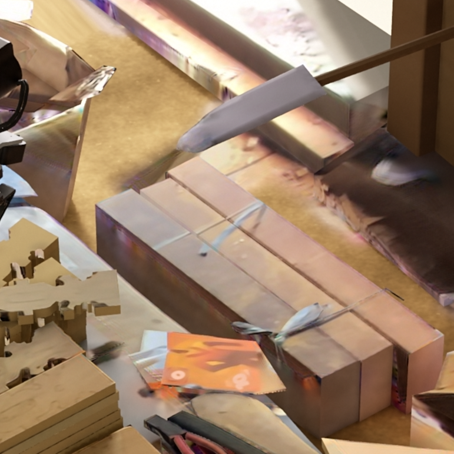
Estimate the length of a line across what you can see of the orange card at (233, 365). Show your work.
Real span ~ 12.8 cm
Edge pixels: (165, 358), (274, 370)
Span in the image = sqrt((274 - 165)**2 + (370 - 358)**2) = 110 px
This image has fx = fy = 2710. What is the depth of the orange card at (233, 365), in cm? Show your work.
Depth = focal length * real span / span in the image = 2710 * 12.8 / 110 = 315.3 cm
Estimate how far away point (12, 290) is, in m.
3.151
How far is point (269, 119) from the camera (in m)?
3.501
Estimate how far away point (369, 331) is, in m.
3.439
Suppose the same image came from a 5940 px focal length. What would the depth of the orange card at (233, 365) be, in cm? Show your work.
Depth = focal length * real span / span in the image = 5940 * 12.8 / 110 = 691.2 cm
